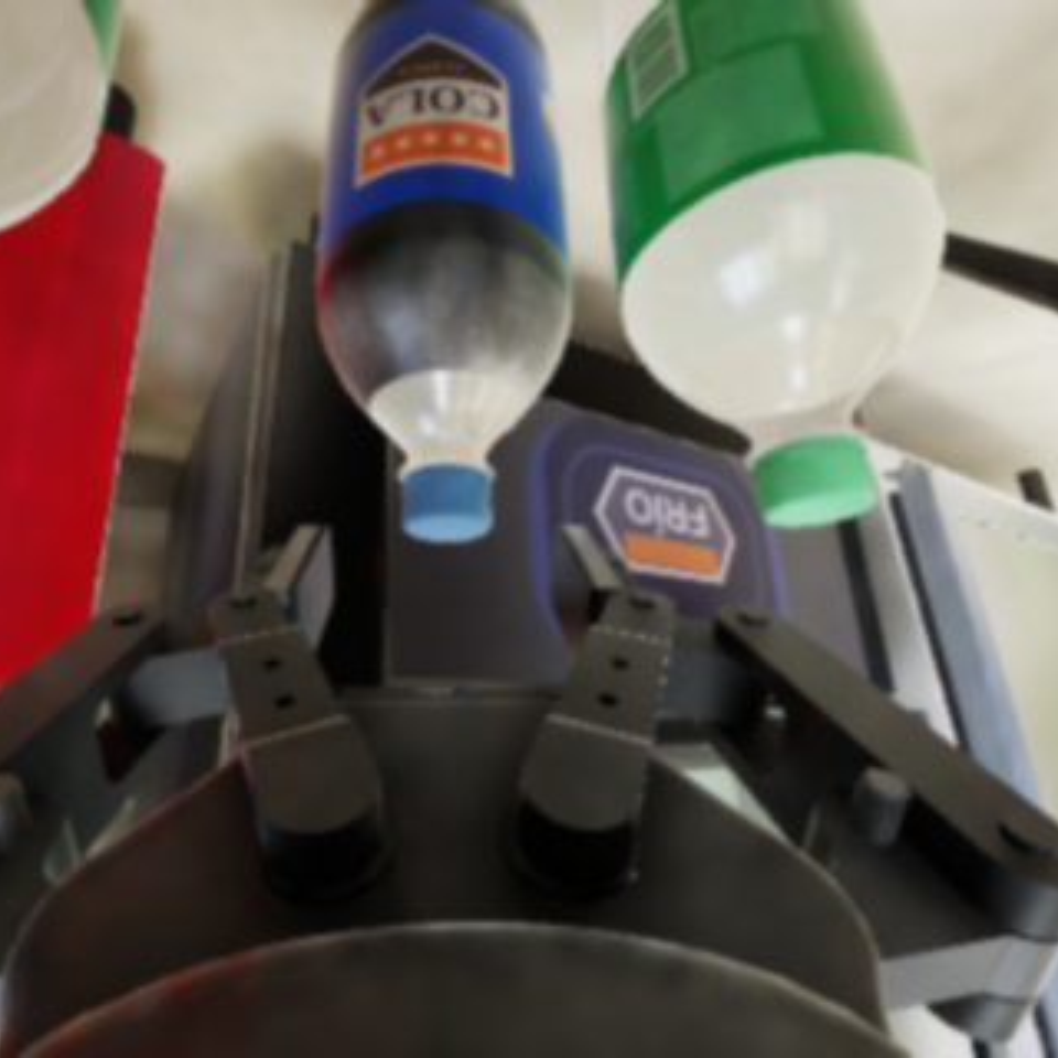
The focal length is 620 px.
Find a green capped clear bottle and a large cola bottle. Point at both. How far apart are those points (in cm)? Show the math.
Green capped clear bottle: pixel (785, 173), depth ≈ 16.1 cm
Large cola bottle: pixel (418, 157), depth ≈ 19.2 cm
Gap across the image ≈ 10.1 cm
Depth gap = 19.2 - 16.1 = 3.1 cm
Total distance = sqrt(gap across the image^2 + depth gap^2) = sqrt(10.1^2 + 3.1^2) = 10.6 cm
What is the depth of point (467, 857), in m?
0.064
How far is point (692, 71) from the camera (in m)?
0.184
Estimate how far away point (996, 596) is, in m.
0.641
